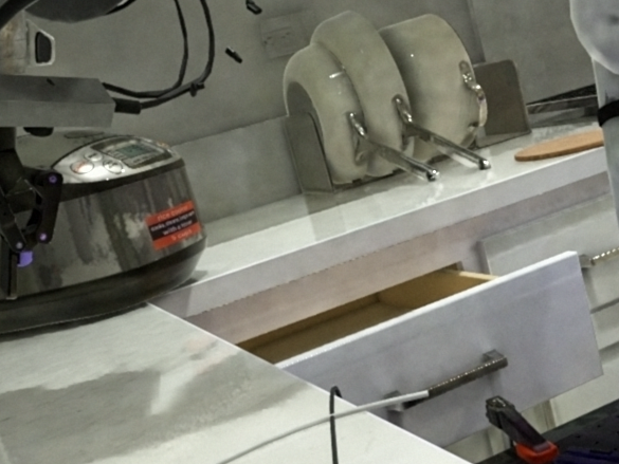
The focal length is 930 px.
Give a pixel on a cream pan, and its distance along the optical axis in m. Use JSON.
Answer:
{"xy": [344, 131], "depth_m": 1.626}

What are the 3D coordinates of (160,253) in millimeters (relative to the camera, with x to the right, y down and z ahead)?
(-168, 25, 1078)

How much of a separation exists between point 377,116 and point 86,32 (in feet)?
1.82

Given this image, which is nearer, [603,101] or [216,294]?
[603,101]

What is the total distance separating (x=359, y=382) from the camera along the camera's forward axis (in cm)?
99.2

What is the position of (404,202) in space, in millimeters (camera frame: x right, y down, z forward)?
(138, -42, 1338)

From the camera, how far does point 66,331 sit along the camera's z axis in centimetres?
105.8

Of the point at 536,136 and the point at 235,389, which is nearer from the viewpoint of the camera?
the point at 235,389

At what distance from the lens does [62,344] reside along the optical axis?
0.99m

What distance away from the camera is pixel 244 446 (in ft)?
1.72

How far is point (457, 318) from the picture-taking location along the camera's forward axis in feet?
3.39

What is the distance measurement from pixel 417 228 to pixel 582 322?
0.864 ft

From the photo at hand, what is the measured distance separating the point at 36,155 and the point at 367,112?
2.217 ft

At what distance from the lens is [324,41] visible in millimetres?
1665

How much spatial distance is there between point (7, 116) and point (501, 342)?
2.041 feet

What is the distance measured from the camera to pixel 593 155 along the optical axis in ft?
4.42

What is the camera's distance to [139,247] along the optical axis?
1.06m
